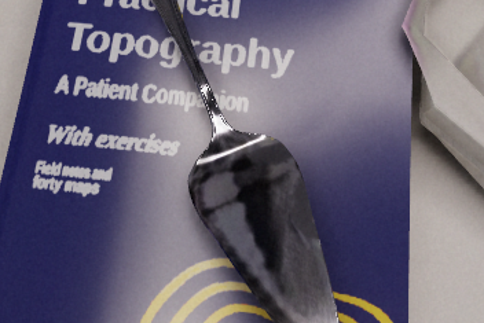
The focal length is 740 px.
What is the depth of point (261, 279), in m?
0.298
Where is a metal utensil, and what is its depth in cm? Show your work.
Location: (238, 206)
Edge pixels: (187, 181), (263, 134)
Apparent size = √((263 - 187)² + (181 - 134)²) = 89 px
True size ≈ 4.0 cm
Depth = focal length · true size / apparent size = 740 · 4.0 / 89 = 33.3 cm
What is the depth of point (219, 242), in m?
0.308
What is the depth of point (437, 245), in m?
0.363
